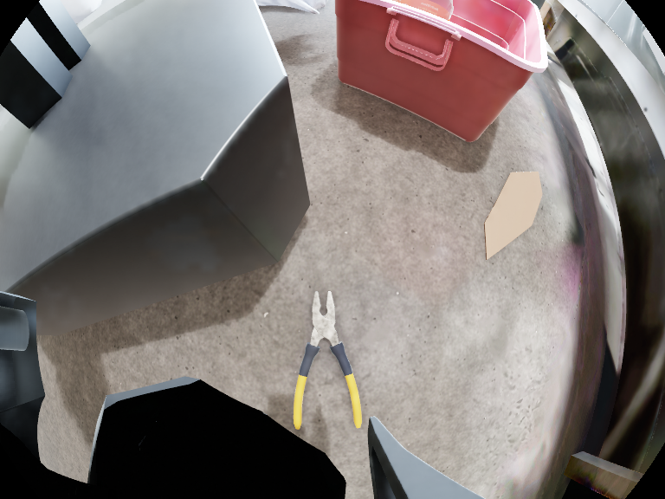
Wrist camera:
### Find the depth of the spot at pixel x=274, y=103.
14.8 centimeters

### Which is closer to where the photo was taken from, the spot at pixel x=446, y=96 or the spot at pixel x=248, y=2?
the spot at pixel x=248, y=2

### Okay, the spot at pixel x=111, y=186 versus the yellow handled pliers at x=322, y=322: which one's closer to the camera?
the spot at pixel x=111, y=186

### depth from camera for the pink plastic tub at x=400, y=59
32.1 centimeters

### Which has the larger distance to the camera, the spot at pixel x=506, y=221 or the spot at pixel x=226, y=45?
the spot at pixel x=506, y=221

### What's the distance to the spot at pixel x=369, y=61 from the camera position?
35.8 centimeters

### Measure how far the yellow handled pliers at x=322, y=322 and the pink plastic tub at x=400, y=59 are from each other.
39.8 centimeters

